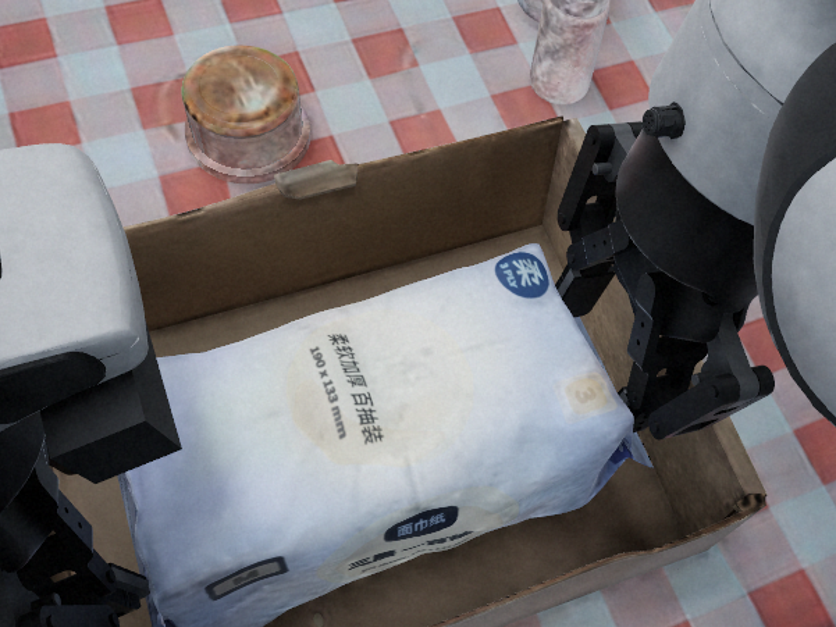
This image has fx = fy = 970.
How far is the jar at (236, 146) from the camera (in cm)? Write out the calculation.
Physical span ≈ 8.1 cm
Opposite edges: (190, 154), (309, 135)
Apparent span = √((309 − 190)² + (154 − 135)²) = 121 px
Distance from the camera = focal length × physical span ÷ apparent span = 970 × 8.1 ÷ 121 = 64.9 cm
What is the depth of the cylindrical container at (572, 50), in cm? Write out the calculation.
Physical span ≈ 4.5 cm
Opposite edges: (535, 44), (596, 55)
Apparent span = √((596 − 535)² + (55 − 44)²) = 62 px
Distance from the camera = focal length × physical span ÷ apparent span = 970 × 4.5 ÷ 62 = 70.4 cm
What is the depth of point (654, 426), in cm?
40.9
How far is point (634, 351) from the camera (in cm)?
40.6
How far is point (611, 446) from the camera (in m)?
0.431
